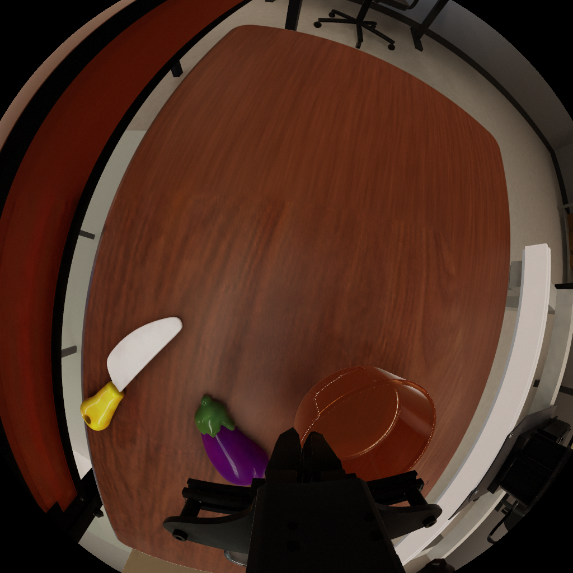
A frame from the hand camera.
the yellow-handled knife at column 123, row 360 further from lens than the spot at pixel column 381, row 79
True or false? False
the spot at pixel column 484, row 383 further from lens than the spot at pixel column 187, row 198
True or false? True
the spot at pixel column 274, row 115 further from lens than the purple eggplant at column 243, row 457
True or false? True
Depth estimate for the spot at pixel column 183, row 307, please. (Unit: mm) 135 mm
